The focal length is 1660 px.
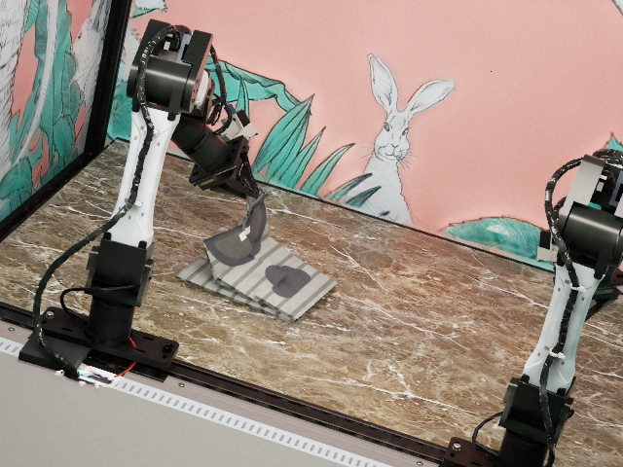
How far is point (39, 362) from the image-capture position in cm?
228.7

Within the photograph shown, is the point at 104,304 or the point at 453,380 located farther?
the point at 453,380

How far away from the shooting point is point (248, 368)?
2419 millimetres

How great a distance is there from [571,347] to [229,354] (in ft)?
1.76

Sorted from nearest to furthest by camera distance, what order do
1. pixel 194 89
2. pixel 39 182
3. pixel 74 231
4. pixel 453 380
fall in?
pixel 194 89
pixel 453 380
pixel 74 231
pixel 39 182

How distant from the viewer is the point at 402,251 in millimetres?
2907

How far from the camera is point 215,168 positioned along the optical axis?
8.599 feet

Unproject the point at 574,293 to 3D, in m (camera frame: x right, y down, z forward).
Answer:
(0.338, 0.077, 2.130)

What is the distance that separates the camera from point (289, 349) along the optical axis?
2.50m

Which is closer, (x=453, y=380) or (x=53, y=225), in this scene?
(x=453, y=380)

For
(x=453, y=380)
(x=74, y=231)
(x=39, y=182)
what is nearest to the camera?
(x=453, y=380)

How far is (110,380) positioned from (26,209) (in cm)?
61.4

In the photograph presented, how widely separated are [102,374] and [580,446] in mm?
704

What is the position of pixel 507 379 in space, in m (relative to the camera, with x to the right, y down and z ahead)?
(0.303, 0.226, 2.561)

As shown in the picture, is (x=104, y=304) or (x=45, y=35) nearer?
(x=104, y=304)

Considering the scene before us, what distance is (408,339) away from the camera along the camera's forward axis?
2.61m

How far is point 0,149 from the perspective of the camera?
2673 millimetres

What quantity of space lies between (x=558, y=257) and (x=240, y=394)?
0.51 meters

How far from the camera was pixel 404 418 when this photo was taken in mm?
2386

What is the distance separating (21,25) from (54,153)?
40.5 cm

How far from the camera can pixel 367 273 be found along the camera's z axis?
2794 millimetres

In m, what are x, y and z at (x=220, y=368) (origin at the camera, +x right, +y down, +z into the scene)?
(-0.132, 0.195, 2.401)

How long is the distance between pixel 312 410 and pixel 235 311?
272 millimetres
